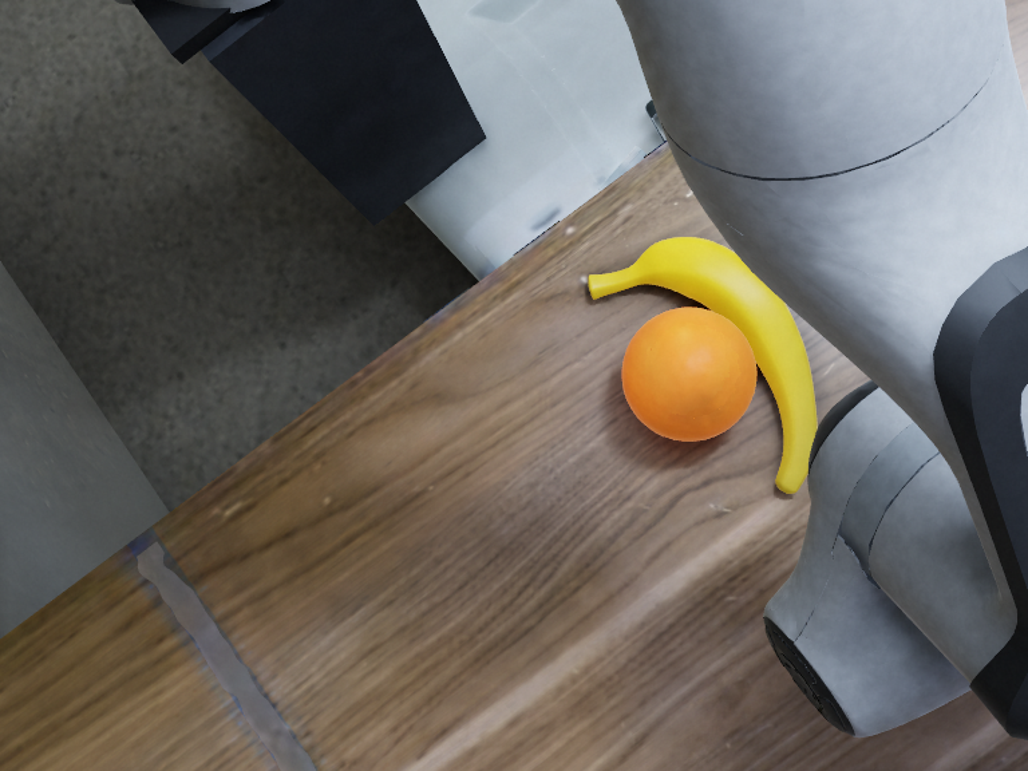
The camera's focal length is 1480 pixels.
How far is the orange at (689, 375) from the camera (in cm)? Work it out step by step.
Physical size ≈ 7.6 cm
Edges: (689, 307), (689, 441)
Size in the image = 441 − 307 = 134 px
Distance from the camera = focal length × physical size ÷ size in the image = 1480 × 7.6 ÷ 134 = 83.9 cm
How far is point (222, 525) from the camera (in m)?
0.921
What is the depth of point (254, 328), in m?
1.822
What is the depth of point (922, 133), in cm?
42.5
